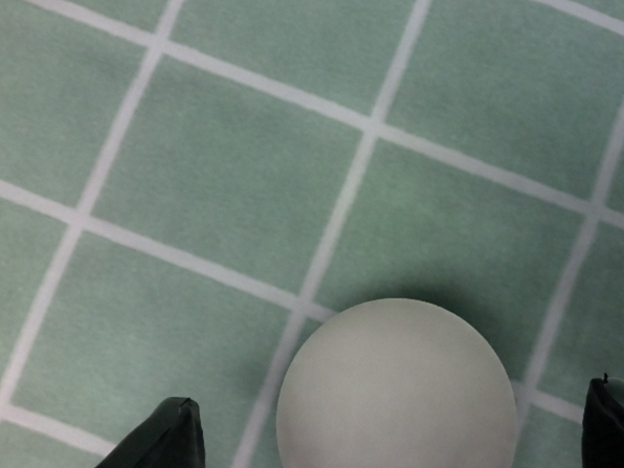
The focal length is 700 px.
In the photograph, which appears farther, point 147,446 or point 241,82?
point 241,82

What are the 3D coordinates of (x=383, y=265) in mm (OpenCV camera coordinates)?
(15, 6, 141)

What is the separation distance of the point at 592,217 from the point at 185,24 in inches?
3.64

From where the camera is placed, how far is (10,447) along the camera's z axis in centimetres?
14.5

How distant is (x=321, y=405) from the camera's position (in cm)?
10.5

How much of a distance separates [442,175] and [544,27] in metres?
0.038

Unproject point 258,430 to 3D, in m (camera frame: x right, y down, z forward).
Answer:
(-0.010, 0.038, 0.141)

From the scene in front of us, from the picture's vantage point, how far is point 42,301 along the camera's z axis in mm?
145

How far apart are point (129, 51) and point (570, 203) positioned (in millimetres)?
96

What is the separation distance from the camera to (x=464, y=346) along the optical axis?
0.108 metres

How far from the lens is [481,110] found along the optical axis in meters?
0.140

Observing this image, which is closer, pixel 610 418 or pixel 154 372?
pixel 610 418

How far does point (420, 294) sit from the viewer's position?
14.0 cm

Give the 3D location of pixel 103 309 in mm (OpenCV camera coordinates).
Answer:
(-41, 15, 145)

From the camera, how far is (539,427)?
0.448 ft

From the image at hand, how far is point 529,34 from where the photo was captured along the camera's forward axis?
0.458 feet

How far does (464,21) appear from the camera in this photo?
0.141 metres

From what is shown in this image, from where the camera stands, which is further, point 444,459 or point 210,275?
point 210,275

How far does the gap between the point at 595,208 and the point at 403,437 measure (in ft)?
0.218

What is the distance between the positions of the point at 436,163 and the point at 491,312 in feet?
0.105

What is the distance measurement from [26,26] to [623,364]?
0.459 ft
